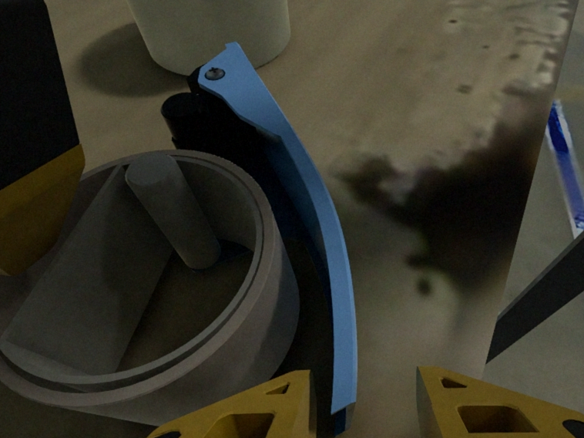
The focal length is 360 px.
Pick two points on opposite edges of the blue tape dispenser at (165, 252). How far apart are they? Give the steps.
Real span ~ 7.3 cm
Edges: (74, 388), (222, 169)
Apparent span = sqrt((222 - 74)**2 + (388 - 169)**2) = 264 px
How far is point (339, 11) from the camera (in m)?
0.282
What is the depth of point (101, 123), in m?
0.211
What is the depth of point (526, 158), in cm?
19.3
